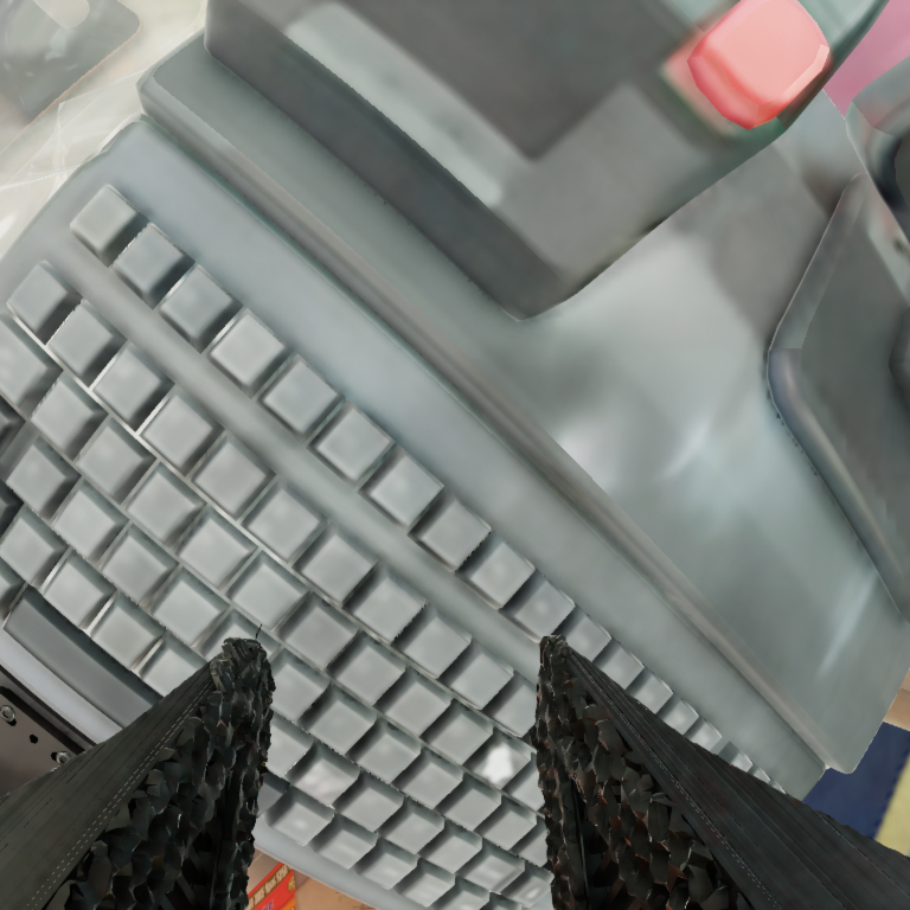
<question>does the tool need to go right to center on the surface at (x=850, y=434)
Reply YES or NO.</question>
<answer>YES</answer>
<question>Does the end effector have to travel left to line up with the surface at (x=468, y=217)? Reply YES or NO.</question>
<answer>NO</answer>
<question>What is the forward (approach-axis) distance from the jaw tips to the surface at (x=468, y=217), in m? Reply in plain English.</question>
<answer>In the gripper's forward direction, the gap from the tips to the surface at (x=468, y=217) measures 0.077 meters.</answer>
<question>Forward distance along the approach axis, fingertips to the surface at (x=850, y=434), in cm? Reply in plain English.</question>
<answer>Ignoring sideways offset, the surface at (x=850, y=434) is ahead of the fingertips along the gripper's pointing direction by 9.9 centimeters.</answer>
